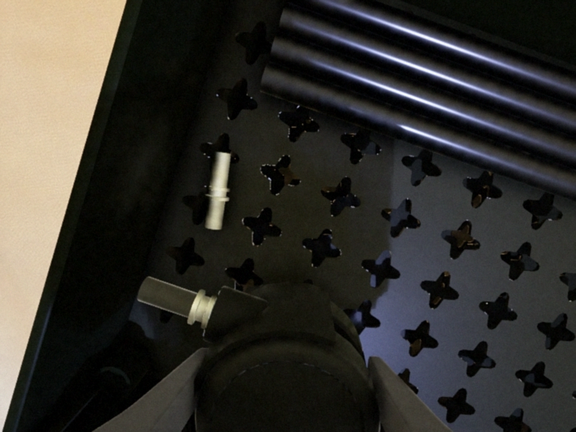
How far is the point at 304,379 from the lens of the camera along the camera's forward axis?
84 mm

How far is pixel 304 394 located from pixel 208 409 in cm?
2.2

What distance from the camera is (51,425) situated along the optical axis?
121 millimetres

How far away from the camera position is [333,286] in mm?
154

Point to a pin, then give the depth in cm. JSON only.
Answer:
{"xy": [214, 223], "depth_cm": 14.5}

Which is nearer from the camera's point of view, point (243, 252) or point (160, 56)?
point (160, 56)

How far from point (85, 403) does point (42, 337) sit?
0.124 feet

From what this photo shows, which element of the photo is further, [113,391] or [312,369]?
[113,391]

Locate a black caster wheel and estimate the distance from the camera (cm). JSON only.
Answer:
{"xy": [292, 358], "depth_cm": 8.2}

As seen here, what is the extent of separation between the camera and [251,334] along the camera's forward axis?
0.084m

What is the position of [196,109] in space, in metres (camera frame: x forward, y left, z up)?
(0.147, 0.036, 0.042)

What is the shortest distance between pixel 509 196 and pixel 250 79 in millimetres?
112

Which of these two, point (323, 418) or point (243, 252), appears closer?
point (323, 418)

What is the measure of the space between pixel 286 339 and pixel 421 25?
116mm

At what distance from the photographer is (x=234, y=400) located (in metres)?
0.085

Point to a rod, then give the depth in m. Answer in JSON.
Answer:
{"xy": [350, 13], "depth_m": 0.133}

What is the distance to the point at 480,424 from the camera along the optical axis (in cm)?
16.0

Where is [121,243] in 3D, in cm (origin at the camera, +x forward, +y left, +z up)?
(12.7, 5.6, -0.9)

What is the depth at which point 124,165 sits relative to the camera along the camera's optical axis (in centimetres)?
11.1

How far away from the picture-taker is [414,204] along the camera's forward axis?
5.90 inches
